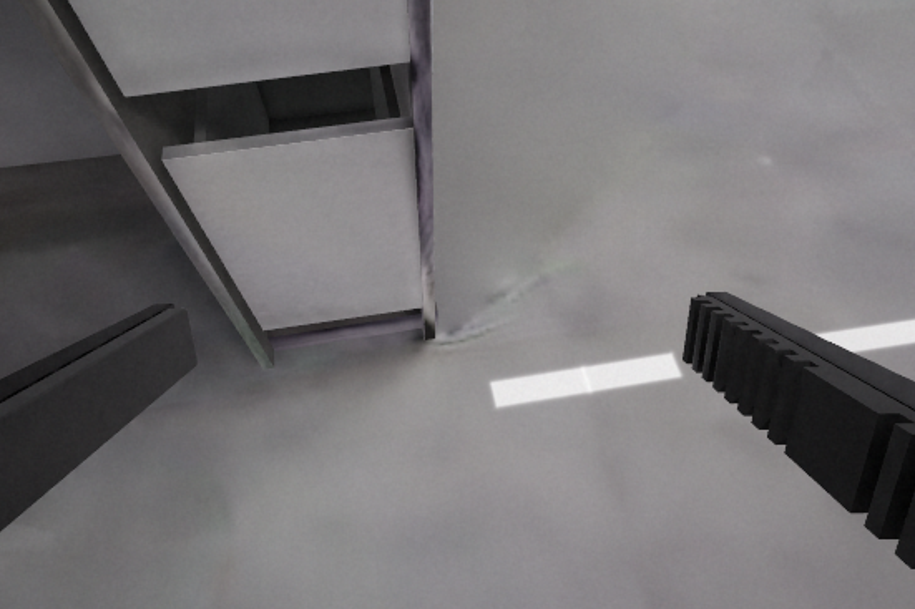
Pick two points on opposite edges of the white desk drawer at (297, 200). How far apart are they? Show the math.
Physical size ≈ 19.7 cm
Endpoints: (193, 214), (416, 186)
Size in the image = √((416 - 193)² + (214 - 186)²) = 225 px
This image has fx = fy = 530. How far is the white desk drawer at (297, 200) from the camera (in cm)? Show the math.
Depth = focal length × physical size / size in the image = 530 × 19.7 / 225 = 46.4 cm
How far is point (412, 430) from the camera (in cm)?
66.4
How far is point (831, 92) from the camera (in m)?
0.985
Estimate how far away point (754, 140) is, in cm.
92.2
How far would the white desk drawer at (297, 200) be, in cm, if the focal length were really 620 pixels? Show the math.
Depth = focal length × physical size / size in the image = 620 × 19.7 / 225 = 54.3 cm
